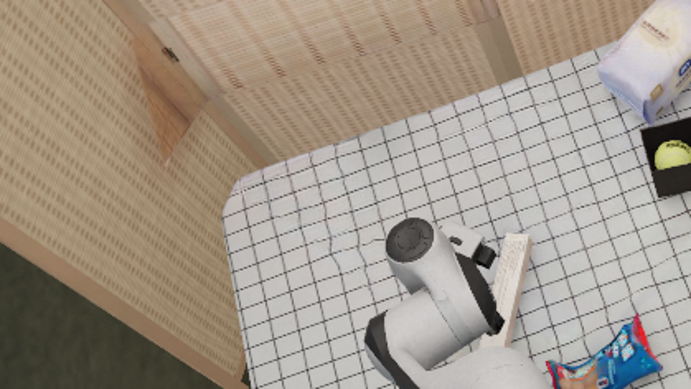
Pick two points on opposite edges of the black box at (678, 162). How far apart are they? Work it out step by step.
Physical span ~ 12.7 cm
Endpoints: (669, 122), (686, 191)
Apparent span = sqrt((686 - 669)**2 + (191 - 122)**2) = 71 px
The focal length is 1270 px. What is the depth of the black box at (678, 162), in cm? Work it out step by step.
Distance from the camera = focal length * physical span / apparent span = 1270 * 12.7 / 71 = 227.2 cm
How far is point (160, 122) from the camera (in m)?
2.541
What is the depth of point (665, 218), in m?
2.218
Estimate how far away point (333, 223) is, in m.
2.354
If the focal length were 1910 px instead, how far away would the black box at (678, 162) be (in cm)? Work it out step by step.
Distance from the camera = focal length * physical span / apparent span = 1910 * 12.7 / 71 = 341.6 cm
